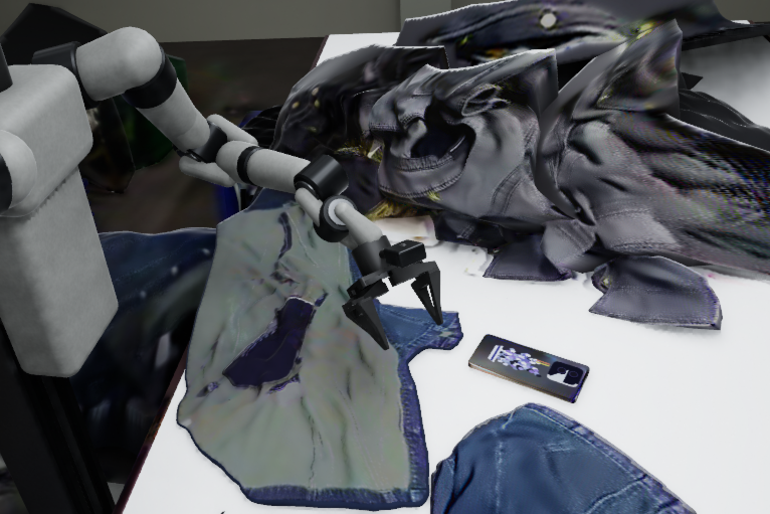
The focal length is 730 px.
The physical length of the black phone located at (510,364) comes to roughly 161mm.
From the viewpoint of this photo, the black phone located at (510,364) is 1092mm away.
